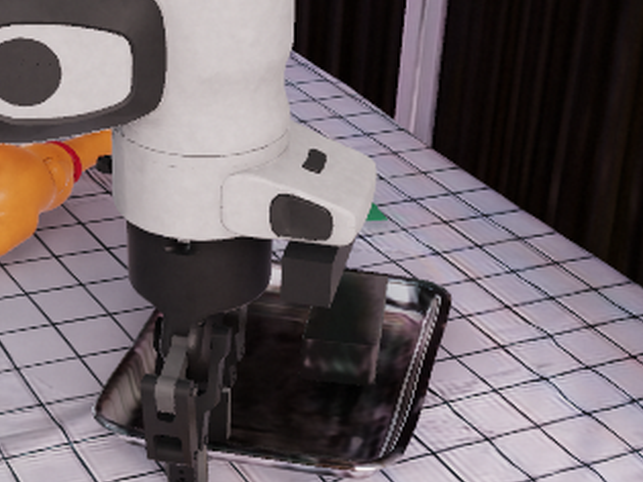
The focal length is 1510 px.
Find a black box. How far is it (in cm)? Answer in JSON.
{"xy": [337, 358], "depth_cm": 95.2}
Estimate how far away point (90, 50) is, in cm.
65.9
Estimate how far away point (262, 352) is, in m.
0.991
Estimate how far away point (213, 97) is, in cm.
70.4
